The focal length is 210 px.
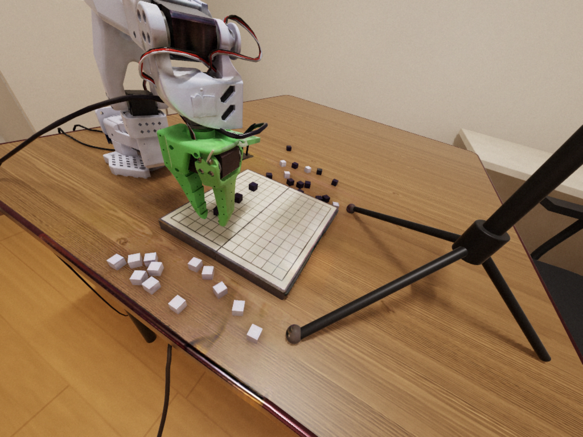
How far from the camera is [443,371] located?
0.677ft

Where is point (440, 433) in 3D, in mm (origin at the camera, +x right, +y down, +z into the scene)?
(119, 172, 171)

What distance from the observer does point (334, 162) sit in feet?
1.769

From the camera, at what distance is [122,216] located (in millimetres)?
287

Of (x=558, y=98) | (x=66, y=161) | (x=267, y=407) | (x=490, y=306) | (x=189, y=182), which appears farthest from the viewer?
(x=558, y=98)

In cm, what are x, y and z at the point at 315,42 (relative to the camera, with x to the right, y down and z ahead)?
(16.2, -117.5, 142.8)

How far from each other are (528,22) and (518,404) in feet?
5.376

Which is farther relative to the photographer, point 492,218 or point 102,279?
point 102,279

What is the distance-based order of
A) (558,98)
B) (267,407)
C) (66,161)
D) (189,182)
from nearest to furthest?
(267,407) < (189,182) < (66,161) < (558,98)

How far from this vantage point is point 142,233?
271mm

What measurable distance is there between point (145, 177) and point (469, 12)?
65.11 inches

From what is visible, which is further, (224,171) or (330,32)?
(330,32)

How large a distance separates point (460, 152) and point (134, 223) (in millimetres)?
1028

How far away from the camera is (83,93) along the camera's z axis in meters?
0.884

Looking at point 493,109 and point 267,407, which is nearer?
point 267,407

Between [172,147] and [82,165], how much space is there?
30.2 centimetres

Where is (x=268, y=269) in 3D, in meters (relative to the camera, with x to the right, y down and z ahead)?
(-0.026, 0.059, 0.242)

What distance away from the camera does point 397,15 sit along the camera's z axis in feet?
3.904

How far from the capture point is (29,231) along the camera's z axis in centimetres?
25.3

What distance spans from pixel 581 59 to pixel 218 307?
5.977 feet

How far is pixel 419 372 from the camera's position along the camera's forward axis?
202mm

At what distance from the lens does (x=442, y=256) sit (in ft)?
0.664

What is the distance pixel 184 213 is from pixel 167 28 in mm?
203
